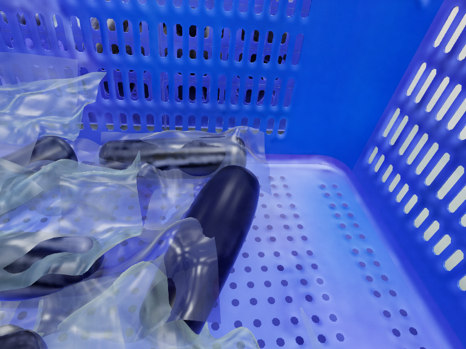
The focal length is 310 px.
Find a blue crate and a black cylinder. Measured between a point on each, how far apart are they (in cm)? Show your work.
Blue crate: at (395, 280), depth: about 24.5 cm
Black cylinder: at (199, 238), depth: about 19.8 cm
Difference in the image plane: about 15.7 cm
Depth difference = 24.5 - 19.8 = 4.7 cm
Distance = sqrt(difference in the image plane^2 + depth difference^2) = sqrt(15.7^2 + 4.7^2) = 16.4 cm
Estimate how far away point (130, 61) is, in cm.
27.4
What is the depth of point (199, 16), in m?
0.260
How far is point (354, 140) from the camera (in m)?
0.330
